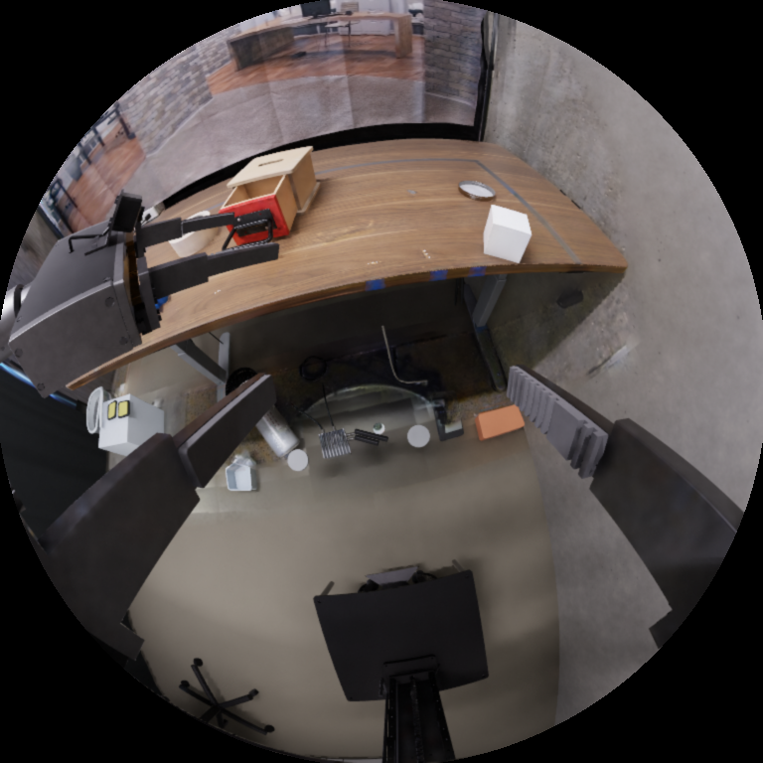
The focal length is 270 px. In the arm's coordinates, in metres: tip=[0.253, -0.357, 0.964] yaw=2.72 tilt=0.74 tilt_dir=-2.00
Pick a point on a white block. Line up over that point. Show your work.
White block: pixel (502, 225)
Going straight down, the gripper lands at: (392, 478)
Gap right in the image: about 0.181 m
Gap up in the image: about 0.306 m
Image right, in the arm's axes = (cos(yaw), sin(yaw)) = (cos(2.72), sin(2.72)) = (-0.912, 0.409)
Image up, in the arm's axes = (-sin(yaw), cos(yaw)) = (-0.409, -0.912)
Move = gap right * image right + gap up * image up = 0.181 * (-0.912, 0.409) + 0.306 * (-0.409, -0.912) = (-0.290, -0.205) m
New position = tip + move = (0.253, -0.357) + (-0.290, -0.205) = (-0.037, -0.562) m
Length of the move = sqrt((-0.290)^2 + (-0.205)^2) = 0.355 m
Lined up to begin with (within 0.02 m)? 0.355 >= 0.02, so no
